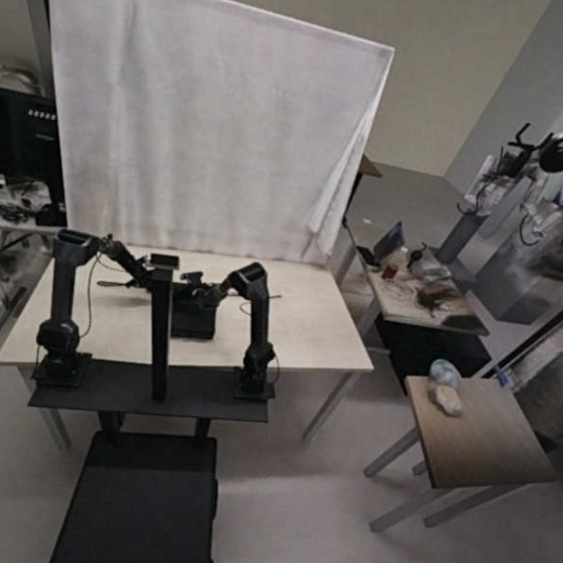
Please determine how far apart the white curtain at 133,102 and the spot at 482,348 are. roughly 2.284 m
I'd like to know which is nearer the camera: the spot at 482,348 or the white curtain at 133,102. the white curtain at 133,102
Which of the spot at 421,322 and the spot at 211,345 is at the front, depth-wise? the spot at 211,345
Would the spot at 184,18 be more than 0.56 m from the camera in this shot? yes
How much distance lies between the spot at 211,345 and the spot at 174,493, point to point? roughly 0.502 m
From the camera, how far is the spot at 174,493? roughly 0.949 m
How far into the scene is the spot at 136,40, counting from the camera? roughly 1.045 m
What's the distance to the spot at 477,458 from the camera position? roughly 1.131 m
